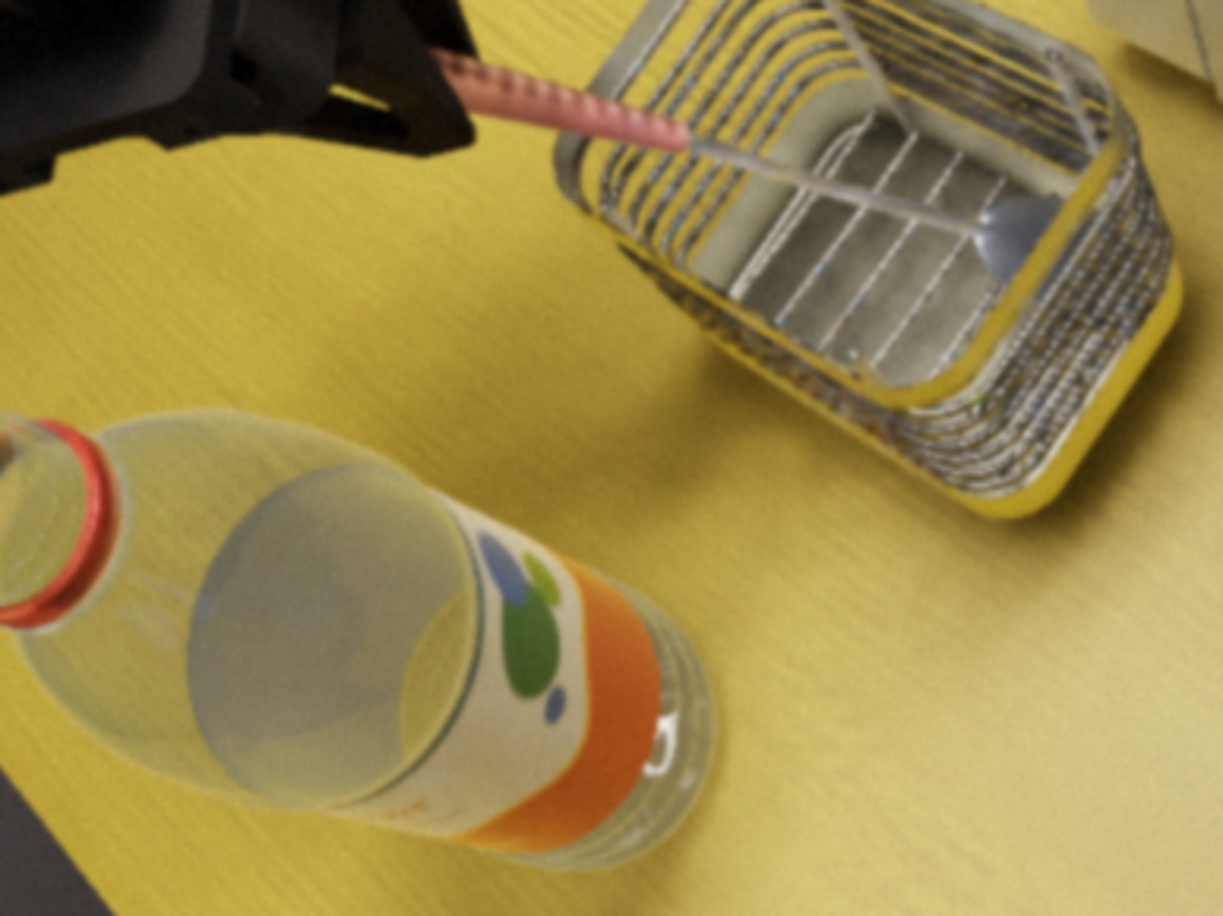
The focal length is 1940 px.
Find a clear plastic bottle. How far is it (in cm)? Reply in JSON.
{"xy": [579, 718], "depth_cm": 38.0}
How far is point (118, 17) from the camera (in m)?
0.309
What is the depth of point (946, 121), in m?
0.458
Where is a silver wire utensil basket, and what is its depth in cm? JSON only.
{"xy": [835, 289], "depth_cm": 47.2}
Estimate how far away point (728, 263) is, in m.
0.482
